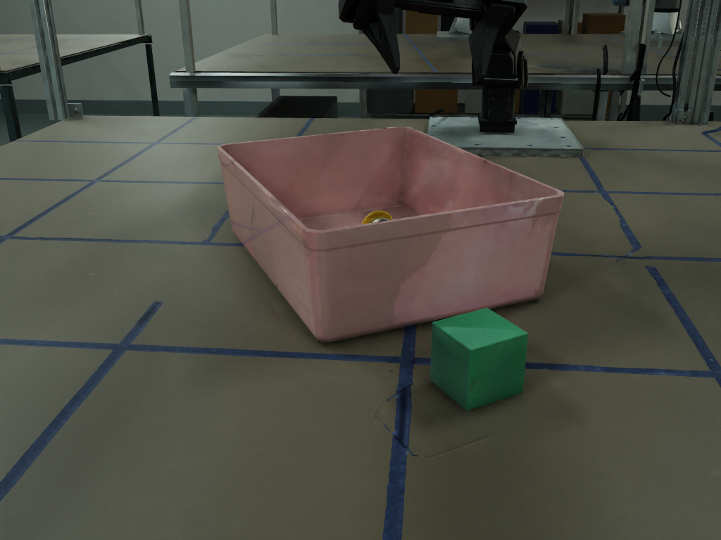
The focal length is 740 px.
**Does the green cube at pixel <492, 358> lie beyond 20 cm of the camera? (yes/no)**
Yes

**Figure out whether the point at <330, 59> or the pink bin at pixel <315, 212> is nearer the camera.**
Of the two, the pink bin at pixel <315, 212> and the point at <330, 59>, the one nearest the camera is the pink bin at pixel <315, 212>.

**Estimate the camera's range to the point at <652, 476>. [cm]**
In camera coordinates, the point at <652, 476> has a depth of 45.0 cm.

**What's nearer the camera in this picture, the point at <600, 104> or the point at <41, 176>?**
For the point at <600, 104> versus the point at <41, 176>, closer to the camera is the point at <41, 176>.

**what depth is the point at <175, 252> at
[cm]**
The point at <175, 252> is at a depth of 80.4 cm.

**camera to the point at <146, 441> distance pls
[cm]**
The camera is separated from the point at <146, 441> by 48.9 cm.

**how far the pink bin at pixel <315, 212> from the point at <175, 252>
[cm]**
The estimated distance from the point at <175, 252> to the pink bin at pixel <315, 212> is 17.9 cm.

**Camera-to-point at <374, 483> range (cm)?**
The point at <374, 483> sits 44.7 cm from the camera.

